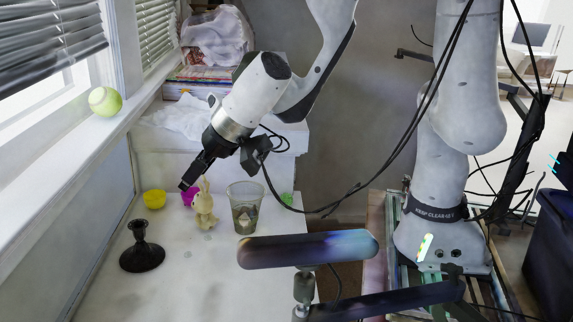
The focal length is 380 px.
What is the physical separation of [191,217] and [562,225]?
0.816 metres

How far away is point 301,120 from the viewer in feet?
2.736

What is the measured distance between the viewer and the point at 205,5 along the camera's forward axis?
4.991ft

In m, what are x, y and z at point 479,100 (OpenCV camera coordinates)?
(0.337, -0.105, 0.666)

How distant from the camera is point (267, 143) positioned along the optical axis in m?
0.850

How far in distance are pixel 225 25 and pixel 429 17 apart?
118.5cm

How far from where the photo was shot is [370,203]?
1.150 m

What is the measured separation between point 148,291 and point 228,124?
0.368 metres

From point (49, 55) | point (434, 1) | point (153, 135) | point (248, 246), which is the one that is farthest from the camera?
point (434, 1)

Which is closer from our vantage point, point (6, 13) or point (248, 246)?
point (248, 246)

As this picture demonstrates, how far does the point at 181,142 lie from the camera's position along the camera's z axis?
0.993 m

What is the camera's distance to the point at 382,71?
2033 millimetres

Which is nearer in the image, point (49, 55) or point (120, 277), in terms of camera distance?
point (49, 55)

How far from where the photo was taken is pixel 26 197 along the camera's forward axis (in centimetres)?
52.1

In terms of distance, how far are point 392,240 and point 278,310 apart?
351mm

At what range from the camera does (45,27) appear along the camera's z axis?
0.589 m

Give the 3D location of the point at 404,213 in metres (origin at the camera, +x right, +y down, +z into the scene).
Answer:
(0.272, 0.122, 0.877)
